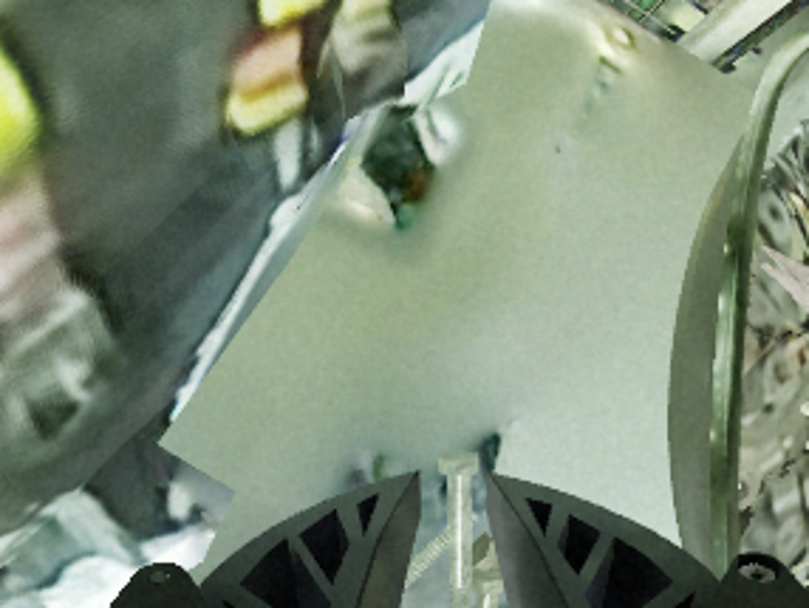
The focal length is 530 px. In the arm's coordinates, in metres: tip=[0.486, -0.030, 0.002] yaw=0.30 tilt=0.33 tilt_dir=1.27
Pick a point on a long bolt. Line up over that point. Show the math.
Long bolt: at (454, 465)
Spot straight below the gripper: (438, 498)
Offset right in the picture: about 0.002 m
Offset up in the picture: about 0.012 m
Picture right, in the arm's axes = (cos(yaw), sin(yaw)) = (cos(0.30), sin(0.30)) = (0.955, 0.296)
Picture up, in the arm's axes = (-sin(yaw), cos(yaw)) = (-0.296, 0.955)
Move = offset right * picture right + offset up * picture up = 0.002 * (0.955, 0.296) + 0.012 * (-0.296, 0.955) = (-0.002, 0.012) m
New position = tip + move = (0.486, -0.030) + (-0.002, 0.012) = (0.484, -0.018) m
Length of the move = sqrt((-0.002)^2 + 0.012^2) = 0.012 m
Lined up to begin with (within 0.02 m)? 0.012 < 0.02, so yes
